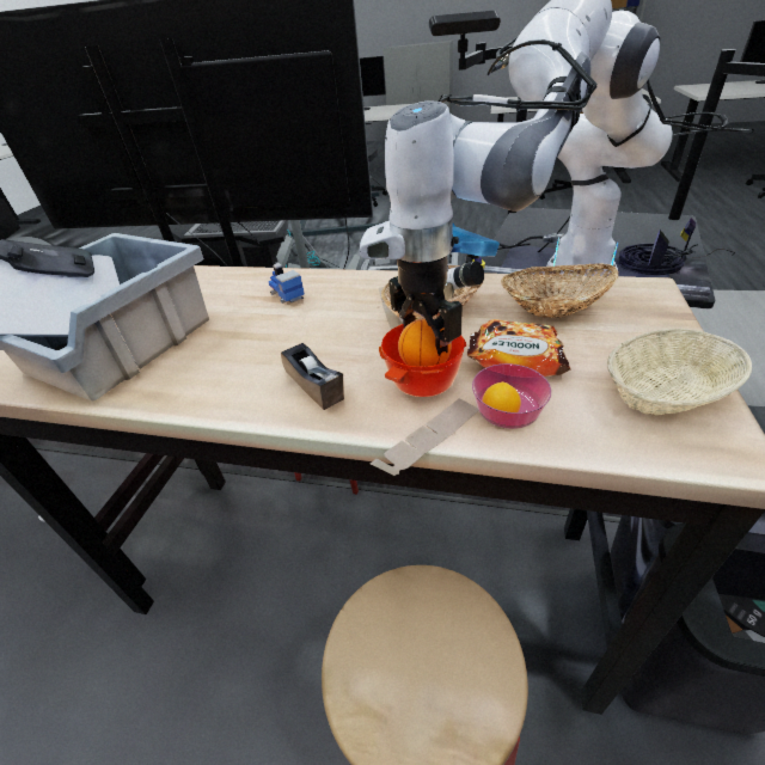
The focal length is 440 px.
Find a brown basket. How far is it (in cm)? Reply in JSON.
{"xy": [536, 305], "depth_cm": 87.3}
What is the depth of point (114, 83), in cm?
173.4
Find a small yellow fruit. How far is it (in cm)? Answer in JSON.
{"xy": [503, 395], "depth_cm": 66.1}
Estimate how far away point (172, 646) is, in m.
1.438
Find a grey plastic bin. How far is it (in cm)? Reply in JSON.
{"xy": [140, 318], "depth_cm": 85.1}
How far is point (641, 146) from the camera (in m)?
0.978
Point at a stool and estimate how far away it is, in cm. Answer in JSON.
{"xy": [412, 667], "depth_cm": 71.2}
